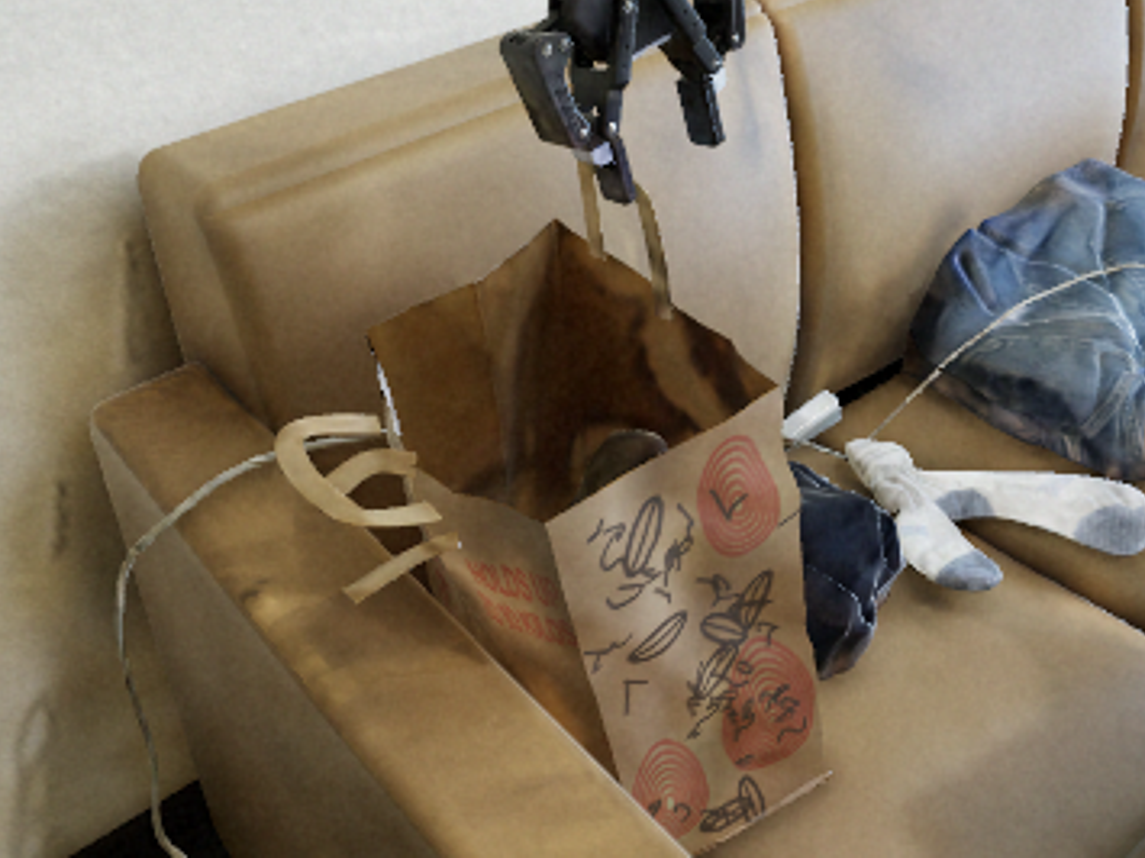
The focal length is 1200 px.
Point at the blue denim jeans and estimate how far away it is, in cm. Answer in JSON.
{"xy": [1136, 327], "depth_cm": 125.5}
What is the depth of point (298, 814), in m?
0.920
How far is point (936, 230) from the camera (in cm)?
129.4
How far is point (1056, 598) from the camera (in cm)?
110.8
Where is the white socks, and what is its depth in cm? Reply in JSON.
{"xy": [1072, 511], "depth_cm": 114.8}
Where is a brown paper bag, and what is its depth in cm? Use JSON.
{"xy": [698, 588], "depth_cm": 74.3}
